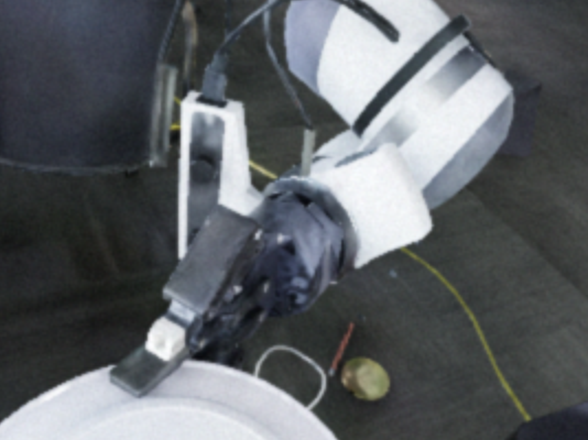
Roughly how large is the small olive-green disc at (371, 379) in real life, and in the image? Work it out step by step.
Real span: about 12.7 cm
Opposite edges: (341, 379), (389, 379)
Apparent span = 389 - 341 = 48 px
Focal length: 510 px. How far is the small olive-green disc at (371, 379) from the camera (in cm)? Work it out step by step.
Distance = focal length * real span / apparent span = 510 * 12.7 / 48 = 134.9 cm
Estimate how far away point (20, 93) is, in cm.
78.9
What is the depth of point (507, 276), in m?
1.72
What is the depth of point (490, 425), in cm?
128.8
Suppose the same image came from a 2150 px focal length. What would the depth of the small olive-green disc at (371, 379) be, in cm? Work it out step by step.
Distance = focal length * real span / apparent span = 2150 * 12.7 / 48 = 568.9 cm
